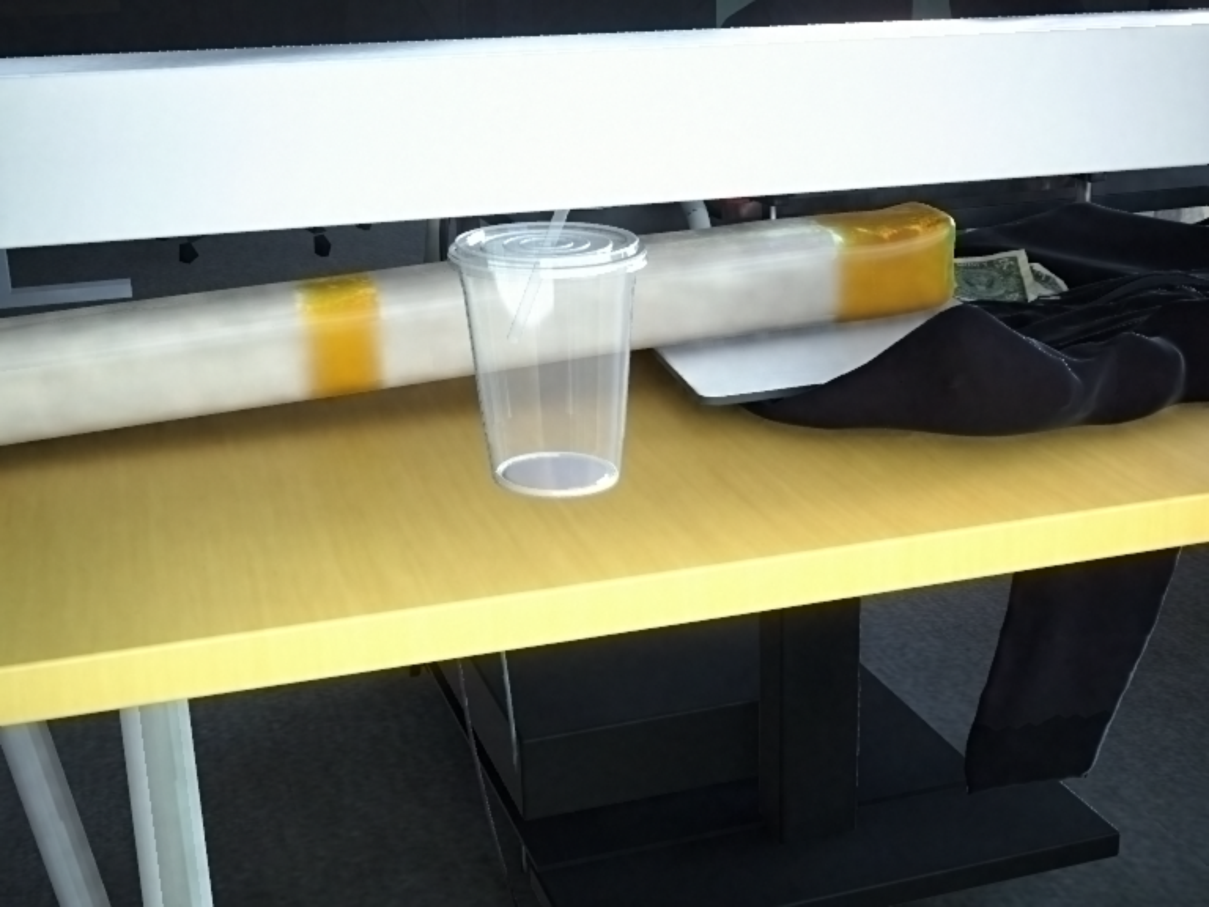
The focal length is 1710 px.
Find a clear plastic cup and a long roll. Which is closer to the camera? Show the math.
Clear plastic cup: pixel (573, 427), depth ~ 79.4 cm
Long roll: pixel (290, 323), depth ~ 90.1 cm
Comparison: 79.4 < 90.1
Closer to the camera: clear plastic cup
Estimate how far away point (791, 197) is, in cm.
128.3
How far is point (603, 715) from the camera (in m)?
1.682
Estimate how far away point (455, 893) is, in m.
1.743
